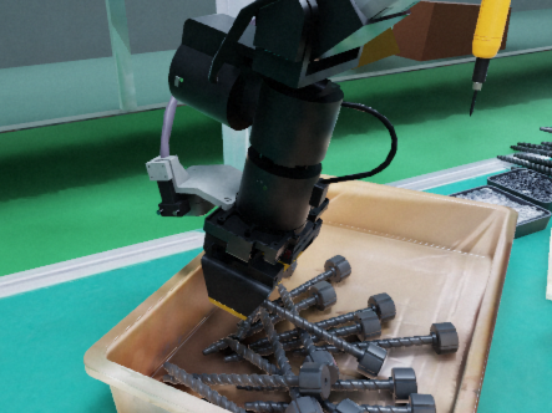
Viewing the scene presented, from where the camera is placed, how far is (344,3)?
29.5cm

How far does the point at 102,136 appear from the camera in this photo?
101.7 centimetres

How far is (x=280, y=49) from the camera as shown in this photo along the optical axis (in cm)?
31.2

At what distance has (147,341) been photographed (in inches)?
16.92

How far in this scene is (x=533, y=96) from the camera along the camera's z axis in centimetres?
123.1

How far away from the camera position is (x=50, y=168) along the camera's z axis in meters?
0.87

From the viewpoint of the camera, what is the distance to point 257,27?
0.32 metres

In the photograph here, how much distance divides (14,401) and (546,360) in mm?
441

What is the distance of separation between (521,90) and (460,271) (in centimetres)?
86.0

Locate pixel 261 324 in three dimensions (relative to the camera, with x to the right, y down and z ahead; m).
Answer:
(-0.014, 0.106, 0.485)

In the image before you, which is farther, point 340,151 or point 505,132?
point 505,132

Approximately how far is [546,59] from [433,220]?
3.998 feet

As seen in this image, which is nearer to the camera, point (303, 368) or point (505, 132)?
point (303, 368)

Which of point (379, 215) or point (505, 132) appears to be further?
point (505, 132)

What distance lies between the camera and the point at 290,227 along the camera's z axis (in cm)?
40.2

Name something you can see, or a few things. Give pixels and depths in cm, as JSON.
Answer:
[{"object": "screwdriver", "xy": [495, 26], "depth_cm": 67.9}, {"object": "rod", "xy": [369, 356], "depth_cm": 42.9}]

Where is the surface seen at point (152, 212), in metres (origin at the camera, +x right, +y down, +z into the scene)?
(-0.169, 0.008, 0.725)

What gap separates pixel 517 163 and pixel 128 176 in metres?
0.60
